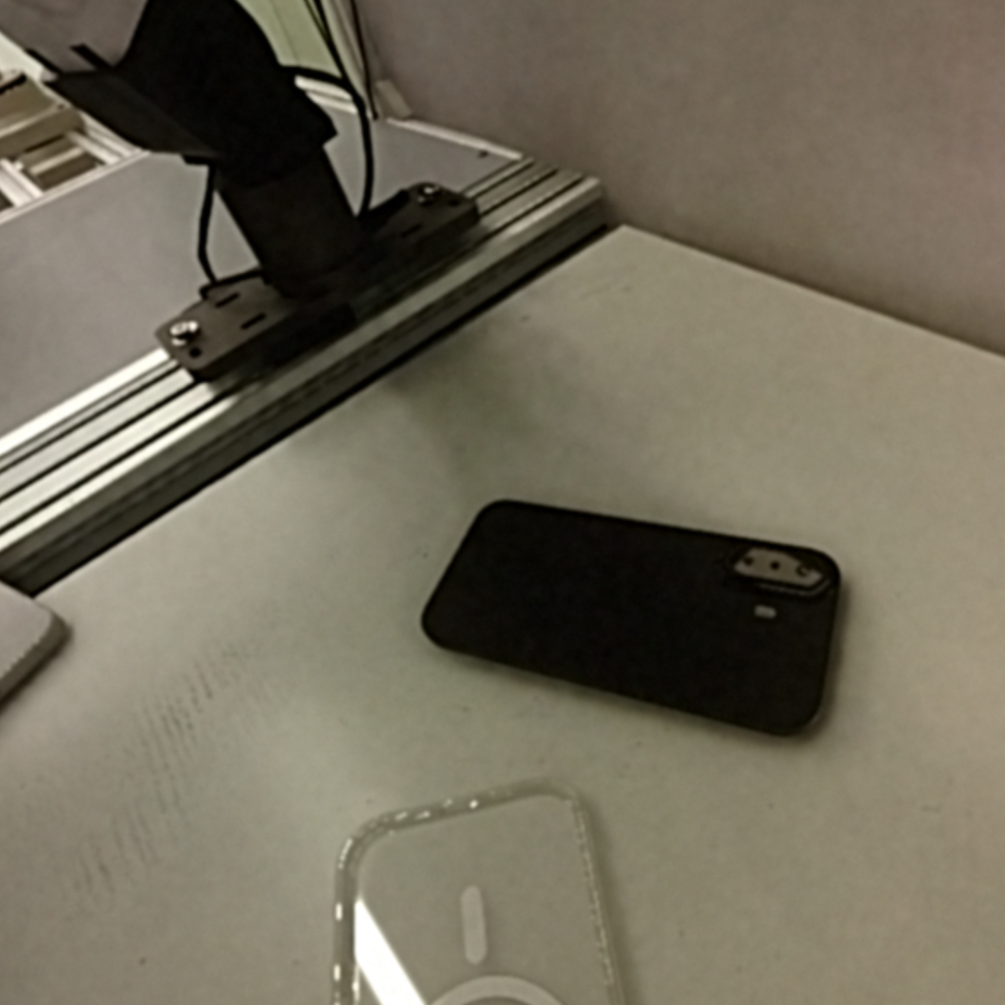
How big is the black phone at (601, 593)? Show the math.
Actual size ~ 14.6 cm
Opposite edges: (452, 556), (829, 651)
Apparent size = sqrt((829 - 452)**2 + (651 - 556)**2) = 389 px
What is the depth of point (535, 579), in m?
0.251
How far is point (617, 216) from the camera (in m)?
0.450
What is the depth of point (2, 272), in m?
0.553
